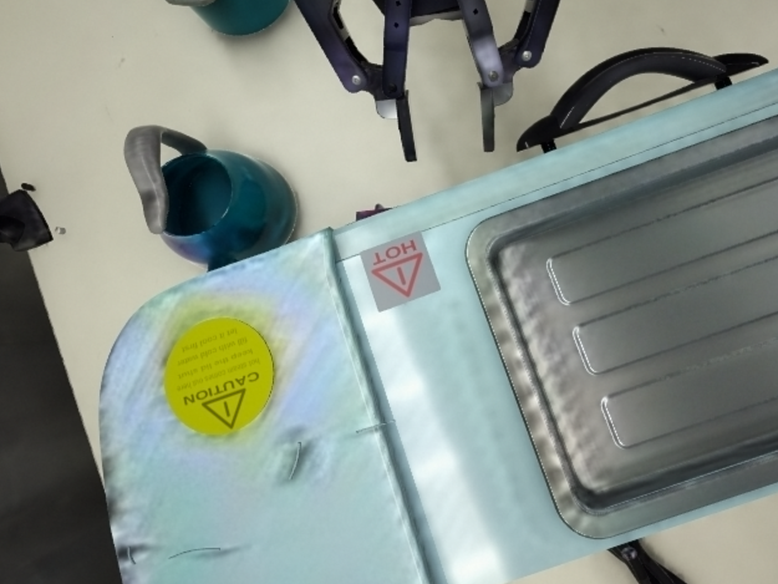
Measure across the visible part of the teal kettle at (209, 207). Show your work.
Physical size: about 13.4 cm
Edge pixels: (133, 181), (290, 235)
Size in pixels = sqrt((290 - 133)^2 + (235 - 181)^2) = 166 px
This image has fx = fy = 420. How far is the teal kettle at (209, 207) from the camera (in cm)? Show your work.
Distance = focal length * physical size / size in pixels = 420 * 13.4 / 166 = 33.9 cm
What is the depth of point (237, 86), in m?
0.437
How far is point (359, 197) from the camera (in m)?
0.416
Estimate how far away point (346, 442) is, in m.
0.187
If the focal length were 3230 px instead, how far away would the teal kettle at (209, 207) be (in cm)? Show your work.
Distance = focal length * physical size / size in pixels = 3230 * 13.4 / 166 = 260.7 cm
